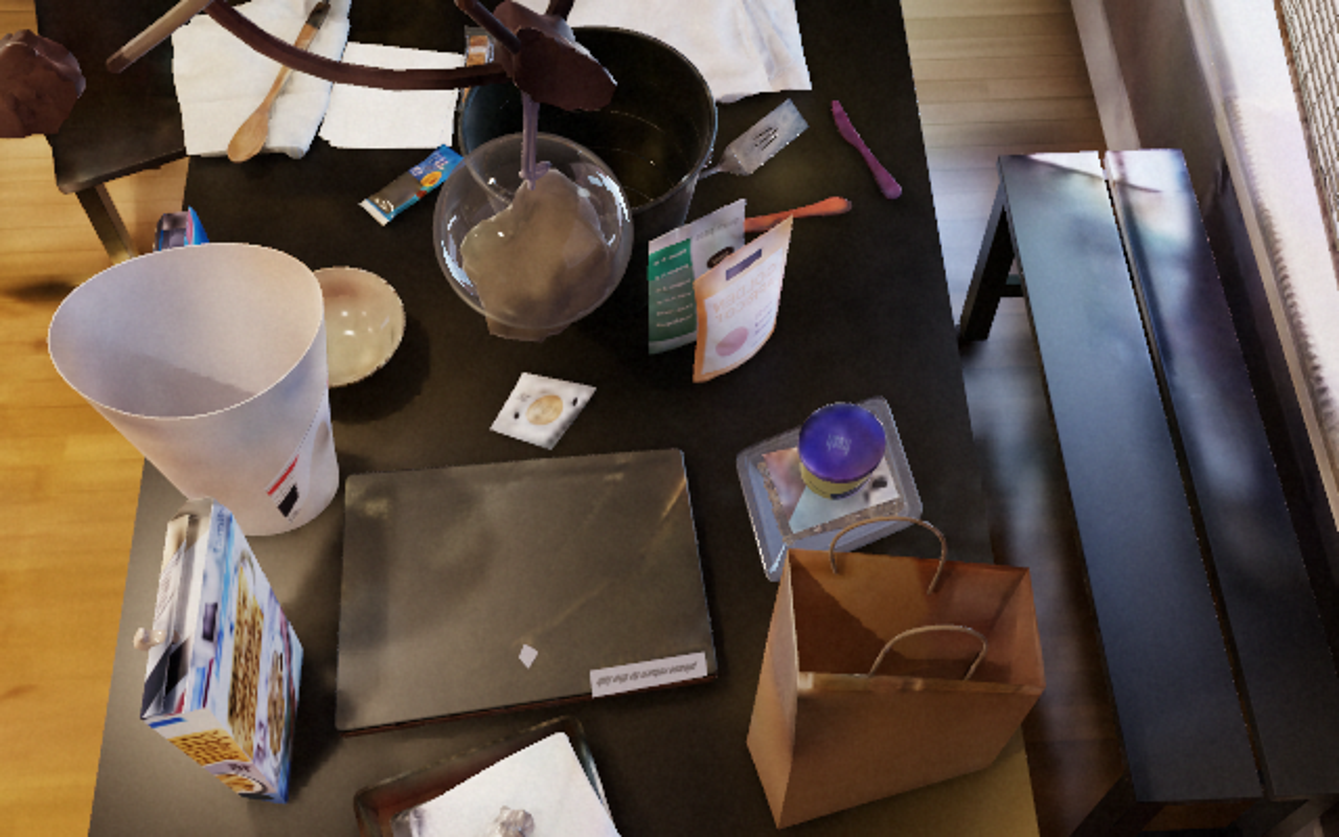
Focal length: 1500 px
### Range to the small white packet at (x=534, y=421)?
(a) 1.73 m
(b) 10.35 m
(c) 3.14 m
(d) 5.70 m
a

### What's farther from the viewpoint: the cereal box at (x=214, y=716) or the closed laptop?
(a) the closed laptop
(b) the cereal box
a

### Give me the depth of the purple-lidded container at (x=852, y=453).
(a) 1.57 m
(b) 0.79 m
a

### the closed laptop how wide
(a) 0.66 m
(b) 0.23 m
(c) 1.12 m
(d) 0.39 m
d

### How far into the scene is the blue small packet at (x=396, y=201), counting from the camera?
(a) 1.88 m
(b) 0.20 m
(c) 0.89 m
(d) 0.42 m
a

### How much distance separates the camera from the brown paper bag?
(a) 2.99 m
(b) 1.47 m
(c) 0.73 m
b

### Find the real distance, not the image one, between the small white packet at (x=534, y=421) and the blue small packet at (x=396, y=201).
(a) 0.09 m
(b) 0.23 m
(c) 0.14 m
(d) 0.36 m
d

